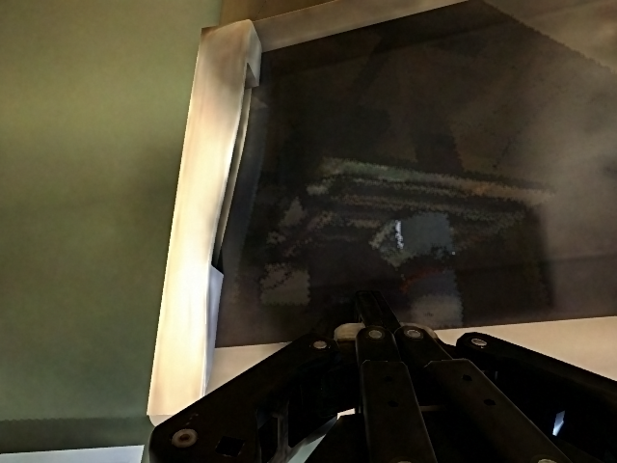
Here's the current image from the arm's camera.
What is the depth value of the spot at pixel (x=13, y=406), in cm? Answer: 38.8 centimetres
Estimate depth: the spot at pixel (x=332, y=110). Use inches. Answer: 9.1 inches
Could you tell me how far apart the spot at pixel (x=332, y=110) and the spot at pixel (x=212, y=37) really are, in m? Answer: 0.118 metres
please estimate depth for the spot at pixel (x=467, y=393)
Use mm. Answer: 87 millimetres
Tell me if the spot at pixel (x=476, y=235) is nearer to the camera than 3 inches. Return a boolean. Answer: false
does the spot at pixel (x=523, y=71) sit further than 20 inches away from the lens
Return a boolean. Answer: false
